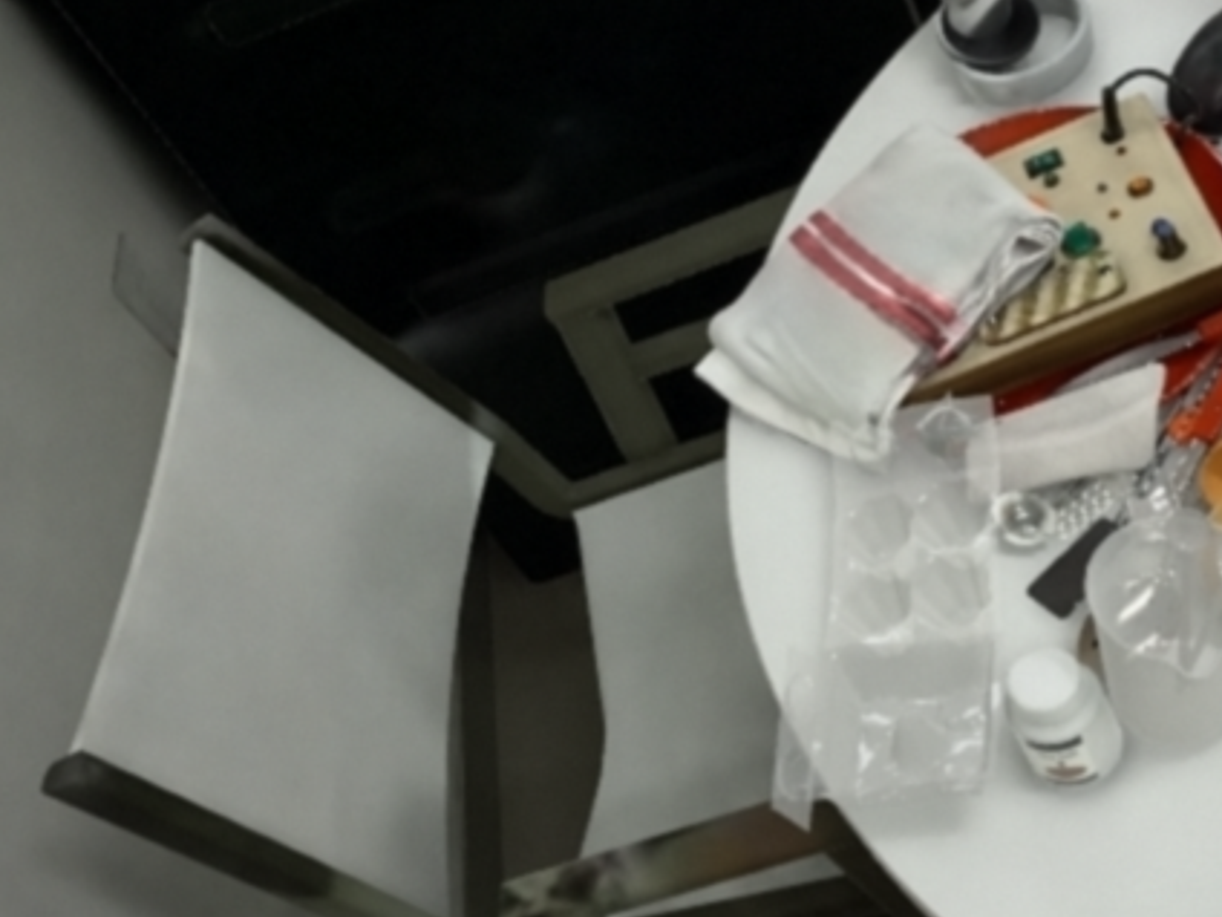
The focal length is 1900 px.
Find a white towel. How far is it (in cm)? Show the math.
Location: (866, 281)
Edges: (755, 420), (994, 170)
Apparent span = √((994 − 755)² + (420 − 170)²) = 346 px
True span ≈ 20.1 cm
Depth = focal length × true span / apparent span = 1900 × 20.1 / 346 = 110.4 cm
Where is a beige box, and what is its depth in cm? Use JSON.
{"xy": [1177, 258], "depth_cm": 101.4}
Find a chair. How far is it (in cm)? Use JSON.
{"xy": [341, 615], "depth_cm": 132.3}
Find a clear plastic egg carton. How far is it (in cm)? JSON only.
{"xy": [843, 713], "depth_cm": 93.4}
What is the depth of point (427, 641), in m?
1.402
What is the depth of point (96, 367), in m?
1.452
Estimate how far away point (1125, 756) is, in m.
0.905
